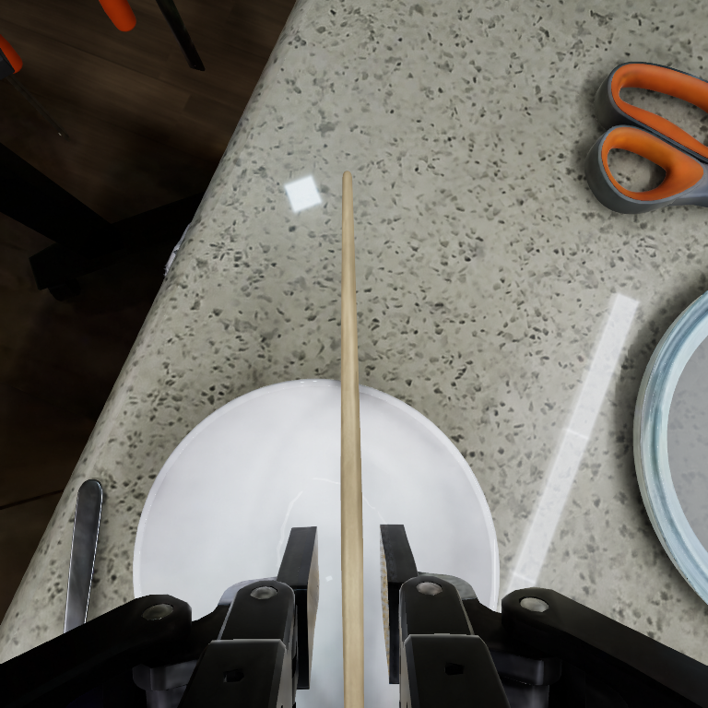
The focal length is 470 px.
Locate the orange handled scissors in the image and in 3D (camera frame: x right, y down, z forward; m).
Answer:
(688, 166), at (0.160, -0.090, 0.226)

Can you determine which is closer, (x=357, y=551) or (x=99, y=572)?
(x=357, y=551)

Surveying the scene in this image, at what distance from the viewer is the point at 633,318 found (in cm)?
23.1

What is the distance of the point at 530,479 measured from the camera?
22.3cm

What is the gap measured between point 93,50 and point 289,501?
143.2cm

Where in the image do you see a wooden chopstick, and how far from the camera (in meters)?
(350, 431), 0.161 meters

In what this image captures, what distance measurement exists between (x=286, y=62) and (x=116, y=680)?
0.269 m

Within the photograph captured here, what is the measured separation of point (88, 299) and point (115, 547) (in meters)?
1.060

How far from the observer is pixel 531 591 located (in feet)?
0.296

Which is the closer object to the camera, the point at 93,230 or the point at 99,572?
the point at 99,572

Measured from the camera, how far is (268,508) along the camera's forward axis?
212 mm

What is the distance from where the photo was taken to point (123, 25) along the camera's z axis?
0.498 meters

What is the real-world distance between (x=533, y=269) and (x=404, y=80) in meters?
0.120

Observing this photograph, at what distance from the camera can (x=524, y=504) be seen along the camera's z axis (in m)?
0.222

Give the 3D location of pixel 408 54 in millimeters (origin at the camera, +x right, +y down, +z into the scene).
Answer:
(29, -158, 249)

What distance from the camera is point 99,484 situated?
0.223 m

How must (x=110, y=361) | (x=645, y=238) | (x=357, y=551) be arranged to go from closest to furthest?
(x=357, y=551)
(x=645, y=238)
(x=110, y=361)

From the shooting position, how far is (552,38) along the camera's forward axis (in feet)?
0.816

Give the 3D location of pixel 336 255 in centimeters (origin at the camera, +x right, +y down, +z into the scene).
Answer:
(-0.9, -4.9, 23.7)
